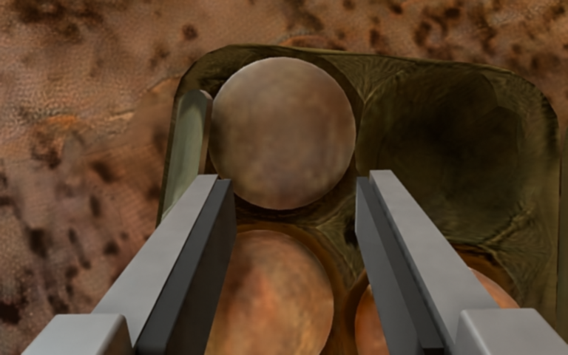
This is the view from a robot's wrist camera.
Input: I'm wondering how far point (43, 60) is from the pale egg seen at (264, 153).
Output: 119 mm.
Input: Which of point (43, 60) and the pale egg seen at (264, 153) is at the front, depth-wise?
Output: The pale egg seen at (264, 153).
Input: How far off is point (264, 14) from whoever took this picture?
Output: 157 mm.
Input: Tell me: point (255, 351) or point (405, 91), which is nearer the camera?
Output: Point (255, 351).
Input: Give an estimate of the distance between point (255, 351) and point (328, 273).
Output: 45 mm.
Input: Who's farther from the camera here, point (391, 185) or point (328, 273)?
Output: Point (328, 273).
